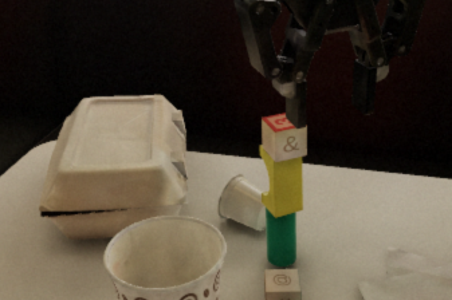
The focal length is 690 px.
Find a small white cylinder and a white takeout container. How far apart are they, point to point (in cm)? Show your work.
Small white cylinder: pixel (247, 200), depth ~ 69.3 cm
White takeout container: pixel (122, 182), depth ~ 68.0 cm
Offset in the image plane ~ 12.6 cm
Depth offset = 69.3 - 68.0 = 1.3 cm
Total distance = sqrt(offset in the image plane**2 + depth offset**2) = sqrt(12.6**2 + 1.3**2) = 12.7 cm
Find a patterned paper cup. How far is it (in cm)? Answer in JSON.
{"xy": [149, 293], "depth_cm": 46.3}
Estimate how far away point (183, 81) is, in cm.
144.3
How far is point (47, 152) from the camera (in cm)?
89.5
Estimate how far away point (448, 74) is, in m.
1.252
